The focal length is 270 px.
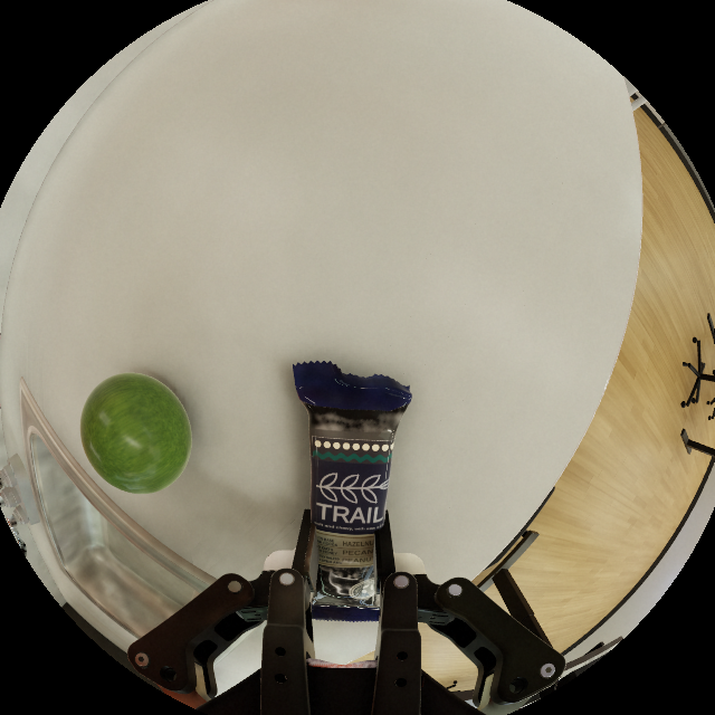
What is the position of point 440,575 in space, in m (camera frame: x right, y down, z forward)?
(0.057, 0.150, 0.134)

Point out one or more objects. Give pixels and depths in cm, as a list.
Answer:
- green lime (151,425): 8.1 cm

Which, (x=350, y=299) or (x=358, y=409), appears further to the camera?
(x=350, y=299)

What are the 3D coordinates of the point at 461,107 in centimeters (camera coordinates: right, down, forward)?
(6.6, -15.8, 10.7)

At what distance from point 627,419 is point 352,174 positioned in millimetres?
1968

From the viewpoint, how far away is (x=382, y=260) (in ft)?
0.383

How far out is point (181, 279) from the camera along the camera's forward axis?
11.7cm

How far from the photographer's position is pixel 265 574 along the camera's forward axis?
7.3 centimetres

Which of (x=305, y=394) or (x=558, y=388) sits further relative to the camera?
(x=558, y=388)

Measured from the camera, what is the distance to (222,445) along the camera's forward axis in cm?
12.5

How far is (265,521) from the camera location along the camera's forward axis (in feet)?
0.423

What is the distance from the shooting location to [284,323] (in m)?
0.119

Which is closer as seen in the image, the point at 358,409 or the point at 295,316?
the point at 358,409

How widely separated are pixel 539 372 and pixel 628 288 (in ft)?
0.370

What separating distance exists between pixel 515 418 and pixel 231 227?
179mm

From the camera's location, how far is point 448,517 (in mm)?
129

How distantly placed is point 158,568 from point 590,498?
6.773 feet

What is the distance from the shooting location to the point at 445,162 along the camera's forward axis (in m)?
0.111
